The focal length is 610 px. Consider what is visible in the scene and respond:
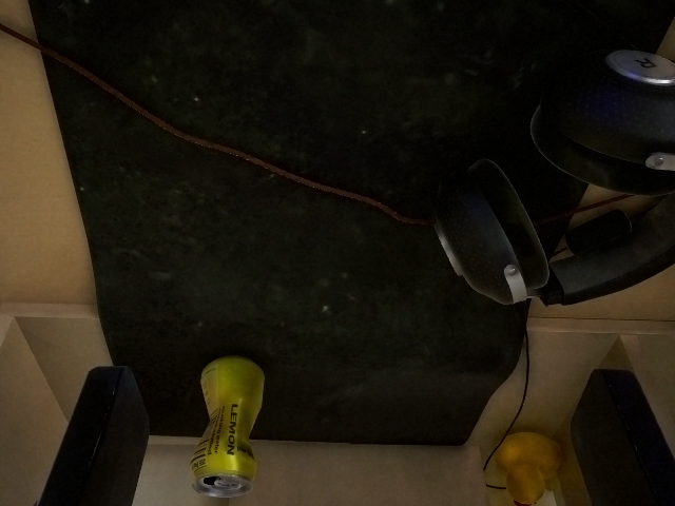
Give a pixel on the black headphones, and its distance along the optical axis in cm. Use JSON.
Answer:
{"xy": [478, 224], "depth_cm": 40.4}

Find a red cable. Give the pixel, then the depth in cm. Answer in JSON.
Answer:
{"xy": [46, 51], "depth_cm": 39.2}

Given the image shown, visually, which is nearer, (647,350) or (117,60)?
(117,60)

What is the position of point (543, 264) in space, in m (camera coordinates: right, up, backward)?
(0.139, -0.007, -0.412)

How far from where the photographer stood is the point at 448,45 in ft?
1.305

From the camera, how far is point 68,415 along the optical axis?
69.9 centimetres

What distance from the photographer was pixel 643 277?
49.3cm

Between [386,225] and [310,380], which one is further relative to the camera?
[310,380]

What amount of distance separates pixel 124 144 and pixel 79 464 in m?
0.389

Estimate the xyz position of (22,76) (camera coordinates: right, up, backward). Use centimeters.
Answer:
(-21.3, 12.0, -41.3)

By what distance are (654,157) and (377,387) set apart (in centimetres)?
39.7

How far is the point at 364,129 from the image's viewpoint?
442 millimetres

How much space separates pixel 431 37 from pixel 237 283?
27.5 centimetres

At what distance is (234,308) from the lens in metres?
0.564

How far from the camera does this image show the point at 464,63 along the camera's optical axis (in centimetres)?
40.7

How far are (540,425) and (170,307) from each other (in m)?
0.458

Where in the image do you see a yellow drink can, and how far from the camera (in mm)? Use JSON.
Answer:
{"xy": [237, 376], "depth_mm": 582}

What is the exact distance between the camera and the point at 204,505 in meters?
0.739

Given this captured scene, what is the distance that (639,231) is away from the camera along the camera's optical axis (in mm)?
493

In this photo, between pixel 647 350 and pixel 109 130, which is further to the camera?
pixel 647 350
